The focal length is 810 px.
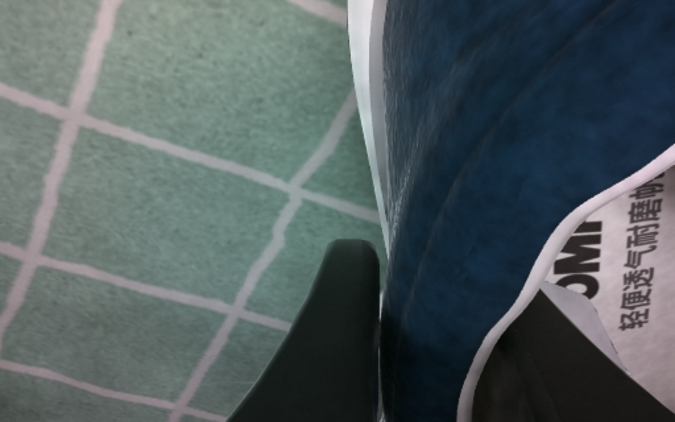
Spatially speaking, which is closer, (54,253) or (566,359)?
(566,359)

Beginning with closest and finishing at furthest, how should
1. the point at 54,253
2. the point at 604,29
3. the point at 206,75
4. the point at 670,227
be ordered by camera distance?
1. the point at 604,29
2. the point at 670,227
3. the point at 206,75
4. the point at 54,253

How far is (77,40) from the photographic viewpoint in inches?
5.68

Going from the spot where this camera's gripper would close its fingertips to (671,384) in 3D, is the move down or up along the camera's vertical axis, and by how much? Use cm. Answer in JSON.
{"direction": "down", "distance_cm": 2.0}

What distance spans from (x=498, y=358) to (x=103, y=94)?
0.328ft

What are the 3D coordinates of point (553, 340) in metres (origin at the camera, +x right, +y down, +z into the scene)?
(0.021, 0.013, 0.080)

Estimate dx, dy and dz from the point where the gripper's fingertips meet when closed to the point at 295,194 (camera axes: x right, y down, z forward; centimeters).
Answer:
(-1.9, -1.6, 5.7)

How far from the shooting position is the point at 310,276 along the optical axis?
0.184 m

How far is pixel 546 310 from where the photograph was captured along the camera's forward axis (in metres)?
0.085

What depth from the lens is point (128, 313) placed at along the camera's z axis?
0.620ft

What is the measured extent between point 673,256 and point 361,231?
6.6 centimetres

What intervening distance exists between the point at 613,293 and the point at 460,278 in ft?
0.243

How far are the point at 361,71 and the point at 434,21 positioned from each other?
0.023 metres

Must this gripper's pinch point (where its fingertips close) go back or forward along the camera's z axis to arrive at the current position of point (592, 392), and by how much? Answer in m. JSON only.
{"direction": "back", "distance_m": 0.040}

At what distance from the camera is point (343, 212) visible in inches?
6.82

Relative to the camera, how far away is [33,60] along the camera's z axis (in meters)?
0.146

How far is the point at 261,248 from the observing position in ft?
0.585

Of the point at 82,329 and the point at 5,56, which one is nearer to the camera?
the point at 5,56

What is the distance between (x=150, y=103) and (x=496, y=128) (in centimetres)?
10.2

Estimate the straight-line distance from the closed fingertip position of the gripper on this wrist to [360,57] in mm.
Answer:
35

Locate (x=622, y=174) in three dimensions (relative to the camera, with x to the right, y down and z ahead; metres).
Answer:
(0.021, -0.003, 0.059)

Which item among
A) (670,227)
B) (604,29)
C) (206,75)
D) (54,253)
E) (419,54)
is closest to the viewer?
(604,29)

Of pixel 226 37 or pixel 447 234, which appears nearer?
pixel 447 234

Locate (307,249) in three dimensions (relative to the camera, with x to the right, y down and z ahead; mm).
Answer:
(-7, 9, 179)

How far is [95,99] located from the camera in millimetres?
152

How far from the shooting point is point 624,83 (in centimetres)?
5.6

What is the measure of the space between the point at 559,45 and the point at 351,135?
3.93 inches
